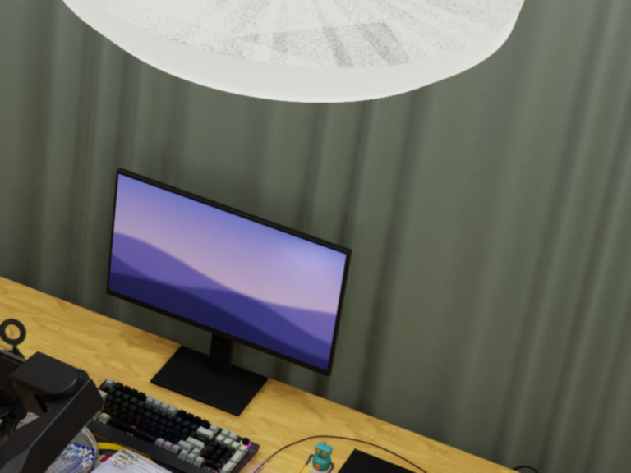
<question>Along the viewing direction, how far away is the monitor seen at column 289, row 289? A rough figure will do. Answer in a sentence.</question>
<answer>In camera coordinates, the monitor seen at column 289, row 289 has a depth of 4.4 metres.</answer>
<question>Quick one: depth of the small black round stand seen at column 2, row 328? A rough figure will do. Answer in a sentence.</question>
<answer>The depth of the small black round stand seen at column 2, row 328 is 4.5 metres.</answer>
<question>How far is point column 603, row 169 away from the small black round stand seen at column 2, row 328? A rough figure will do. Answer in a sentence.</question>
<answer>The estimated distance from the small black round stand seen at column 2, row 328 to point column 603, row 169 is 1.4 metres.</answer>
